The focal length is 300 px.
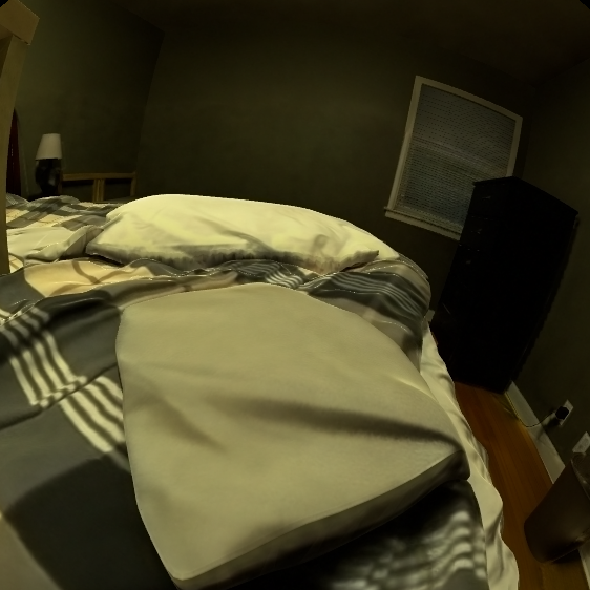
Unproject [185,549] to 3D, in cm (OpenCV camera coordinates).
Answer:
(-3.3, 7.4, 6.1)

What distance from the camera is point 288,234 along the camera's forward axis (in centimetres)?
53.0

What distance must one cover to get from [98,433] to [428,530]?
182mm

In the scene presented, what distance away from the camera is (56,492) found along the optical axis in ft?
0.243

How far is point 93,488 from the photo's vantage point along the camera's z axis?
8.6cm

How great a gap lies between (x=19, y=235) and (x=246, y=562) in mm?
838

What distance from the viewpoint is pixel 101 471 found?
0.096 metres

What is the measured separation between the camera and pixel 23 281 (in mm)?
268

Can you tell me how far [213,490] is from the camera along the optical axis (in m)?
0.079

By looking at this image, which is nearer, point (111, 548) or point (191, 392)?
point (111, 548)

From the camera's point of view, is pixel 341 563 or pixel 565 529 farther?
pixel 565 529

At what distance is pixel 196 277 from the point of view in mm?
311

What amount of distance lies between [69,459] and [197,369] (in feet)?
0.256

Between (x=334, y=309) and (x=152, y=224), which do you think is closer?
(x=334, y=309)

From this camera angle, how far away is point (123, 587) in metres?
0.054

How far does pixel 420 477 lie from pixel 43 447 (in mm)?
169

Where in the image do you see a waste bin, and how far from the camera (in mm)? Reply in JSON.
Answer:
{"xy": [559, 533], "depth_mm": 448}

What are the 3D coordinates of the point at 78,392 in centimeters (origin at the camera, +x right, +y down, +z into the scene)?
(-13.3, 5.5, 14.2)

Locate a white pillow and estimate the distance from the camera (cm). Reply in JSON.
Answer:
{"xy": [152, 228], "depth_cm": 45.6}
